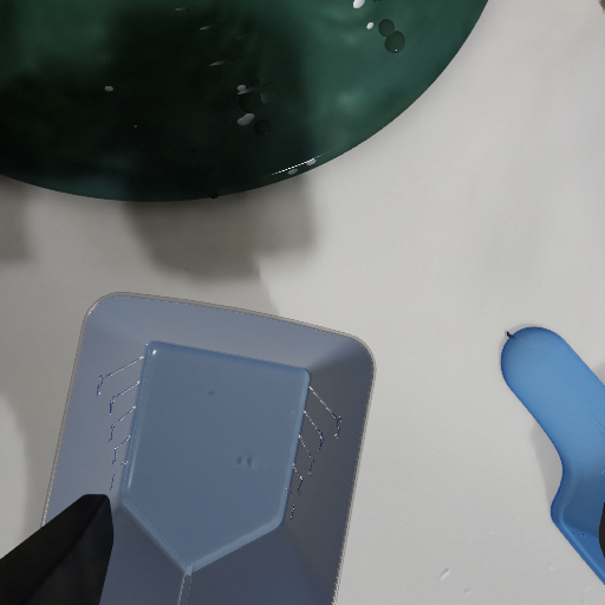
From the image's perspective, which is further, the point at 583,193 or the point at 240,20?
the point at 583,193

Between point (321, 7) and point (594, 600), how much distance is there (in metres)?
0.212

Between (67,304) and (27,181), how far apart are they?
0.039 metres

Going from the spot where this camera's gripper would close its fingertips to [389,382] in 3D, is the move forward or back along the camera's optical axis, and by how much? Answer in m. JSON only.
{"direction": "forward", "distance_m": 0.098}

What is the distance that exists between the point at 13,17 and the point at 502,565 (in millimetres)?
228

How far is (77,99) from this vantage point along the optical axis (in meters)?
0.199

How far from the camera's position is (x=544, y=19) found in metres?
0.226

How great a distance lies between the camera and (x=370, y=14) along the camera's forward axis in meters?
0.209

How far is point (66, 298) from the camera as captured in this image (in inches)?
8.12

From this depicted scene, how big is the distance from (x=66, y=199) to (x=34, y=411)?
67mm

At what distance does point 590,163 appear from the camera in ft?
0.741

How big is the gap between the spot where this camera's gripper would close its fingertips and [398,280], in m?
0.112

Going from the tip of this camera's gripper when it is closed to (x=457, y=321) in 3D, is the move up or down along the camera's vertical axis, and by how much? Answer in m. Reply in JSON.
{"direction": "up", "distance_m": 0.032}

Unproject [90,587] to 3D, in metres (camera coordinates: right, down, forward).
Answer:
(-0.034, 0.045, 0.105)

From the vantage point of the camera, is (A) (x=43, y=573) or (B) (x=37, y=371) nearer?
(A) (x=43, y=573)

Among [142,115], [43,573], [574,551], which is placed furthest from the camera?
[574,551]

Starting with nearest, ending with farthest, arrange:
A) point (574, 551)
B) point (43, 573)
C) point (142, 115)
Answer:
point (43, 573) → point (142, 115) → point (574, 551)

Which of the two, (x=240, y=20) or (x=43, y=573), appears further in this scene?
(x=240, y=20)

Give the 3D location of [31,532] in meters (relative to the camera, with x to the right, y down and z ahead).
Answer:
(-0.083, 0.070, 0.203)

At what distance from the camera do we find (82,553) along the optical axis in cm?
10.1

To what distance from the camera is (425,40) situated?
0.702ft

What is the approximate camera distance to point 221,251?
0.695ft

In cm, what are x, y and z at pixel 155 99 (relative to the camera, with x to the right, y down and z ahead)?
(-4.4, -6.1, 20.0)

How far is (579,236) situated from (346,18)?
0.346ft

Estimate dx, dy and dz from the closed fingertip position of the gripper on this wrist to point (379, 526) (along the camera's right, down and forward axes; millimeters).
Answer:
(15, 34, 97)

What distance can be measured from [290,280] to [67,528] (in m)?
0.123

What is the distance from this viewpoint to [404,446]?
8.51 inches
